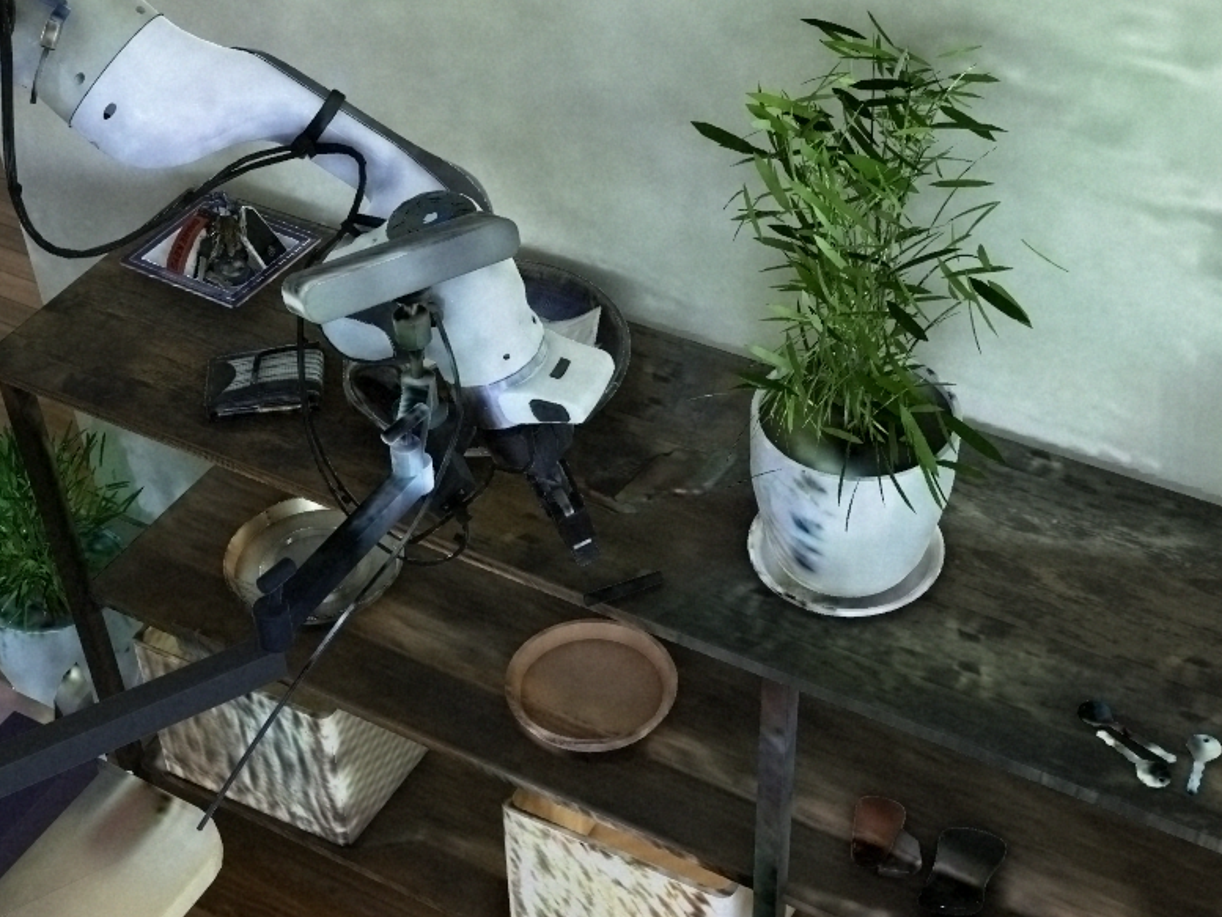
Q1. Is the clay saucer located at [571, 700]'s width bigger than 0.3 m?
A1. No

